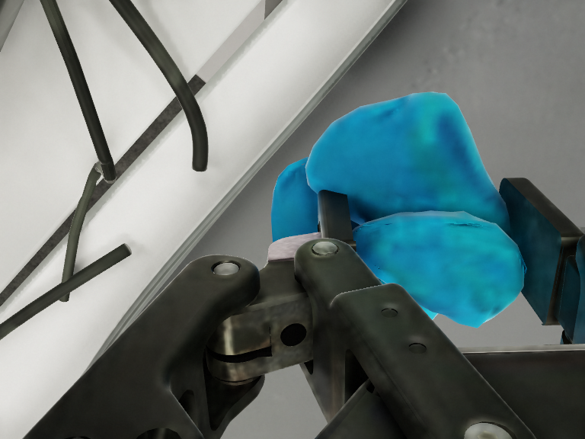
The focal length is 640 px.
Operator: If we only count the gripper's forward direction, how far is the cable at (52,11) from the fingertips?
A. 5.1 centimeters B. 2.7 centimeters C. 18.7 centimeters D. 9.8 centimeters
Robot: A
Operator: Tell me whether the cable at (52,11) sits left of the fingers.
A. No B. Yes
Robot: B
